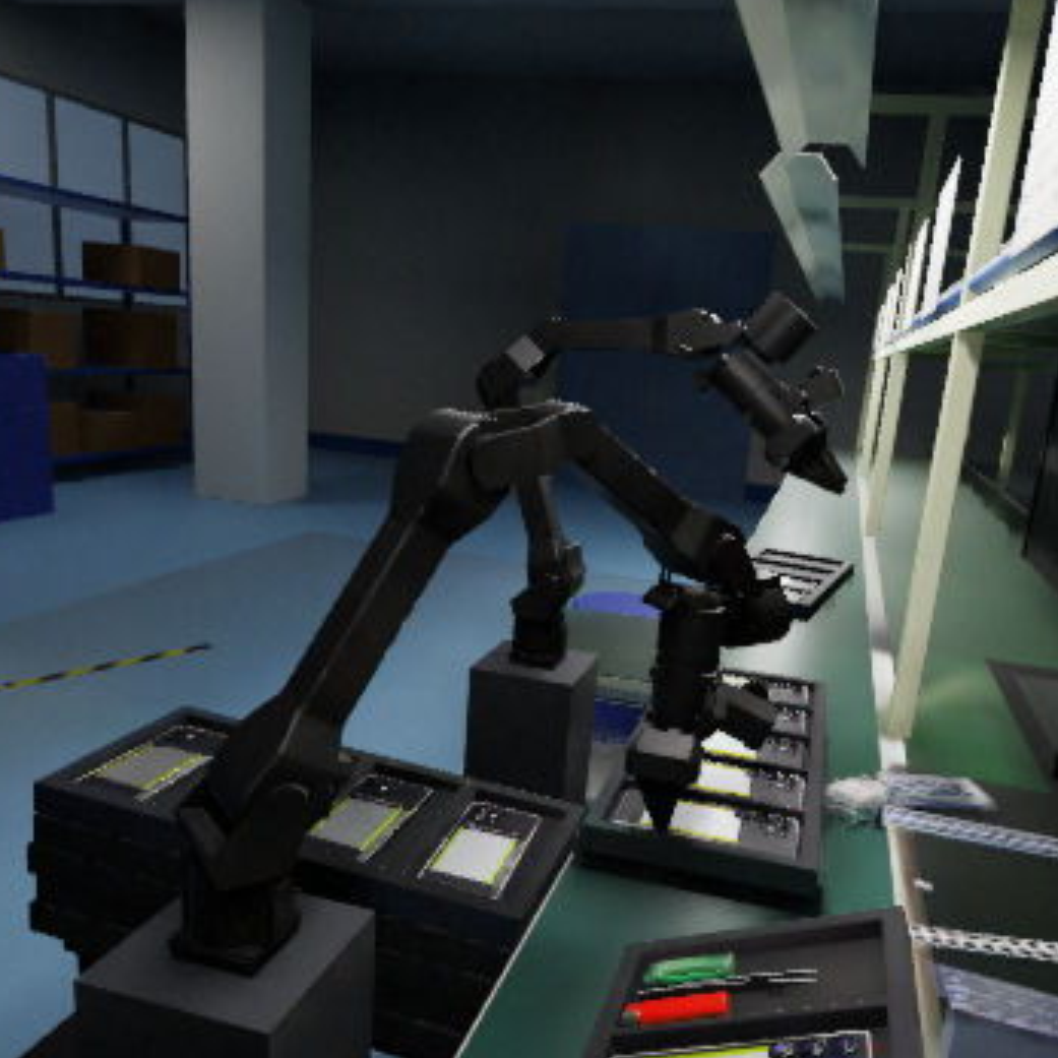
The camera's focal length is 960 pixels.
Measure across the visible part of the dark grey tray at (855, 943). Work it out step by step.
Real size ≈ 21.0 cm
Edges: (582, 1056), (923, 1056)
Size in the image = 923 - 582 = 341 px
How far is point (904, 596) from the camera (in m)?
2.07
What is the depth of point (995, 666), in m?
1.61
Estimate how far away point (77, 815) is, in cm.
92.7
